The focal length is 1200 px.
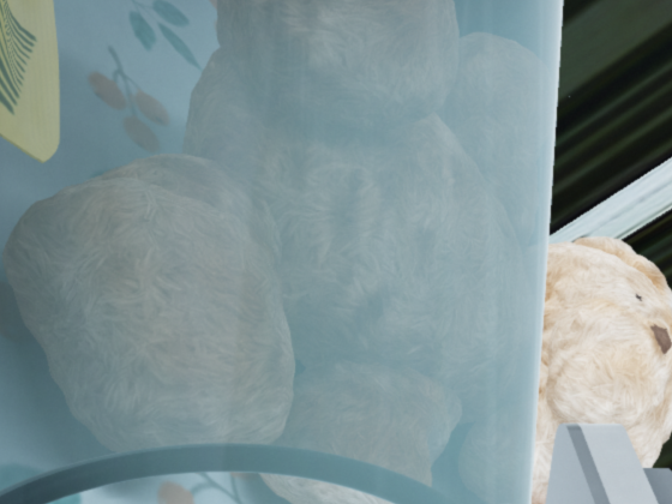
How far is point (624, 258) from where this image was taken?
0.62m

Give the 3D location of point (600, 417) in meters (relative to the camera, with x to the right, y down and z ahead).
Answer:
(0.110, 0.069, 0.506)

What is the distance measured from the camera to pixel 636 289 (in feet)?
1.83

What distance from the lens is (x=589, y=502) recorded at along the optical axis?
0.13 metres

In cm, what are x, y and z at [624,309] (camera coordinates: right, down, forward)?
(12.8, 2.6, 54.3)

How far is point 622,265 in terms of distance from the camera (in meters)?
0.58

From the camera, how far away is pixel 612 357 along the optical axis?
504 mm

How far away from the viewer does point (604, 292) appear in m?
0.55

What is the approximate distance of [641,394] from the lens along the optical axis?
0.51m

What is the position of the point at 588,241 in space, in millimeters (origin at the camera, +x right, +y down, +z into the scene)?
(130, -5, 633)

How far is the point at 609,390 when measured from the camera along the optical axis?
50.3 centimetres

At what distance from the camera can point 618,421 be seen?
0.51 metres
